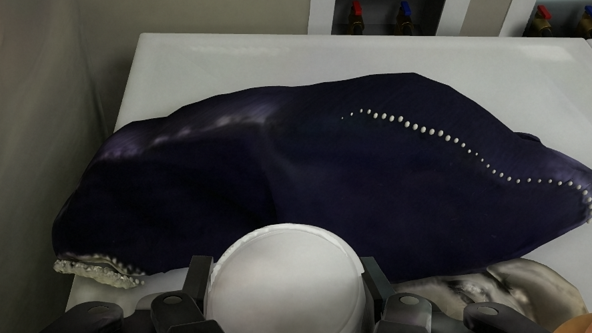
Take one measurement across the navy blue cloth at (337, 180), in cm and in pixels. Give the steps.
Physical span: about 49.6 cm
Opposite edges: (72, 192), (591, 169)
Apparent span = sqrt((591 - 72)^2 + (192 - 169)^2) = 520 px
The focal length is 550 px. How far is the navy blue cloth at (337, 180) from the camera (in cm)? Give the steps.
Depth = focal length * physical span / apparent span = 550 * 49.6 / 520 = 52.5 cm
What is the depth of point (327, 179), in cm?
47.4
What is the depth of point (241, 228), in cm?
54.2
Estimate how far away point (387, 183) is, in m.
0.479
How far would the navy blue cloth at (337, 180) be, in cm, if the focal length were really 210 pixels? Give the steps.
Depth = focal length * physical span / apparent span = 210 * 49.6 / 520 = 20.0 cm
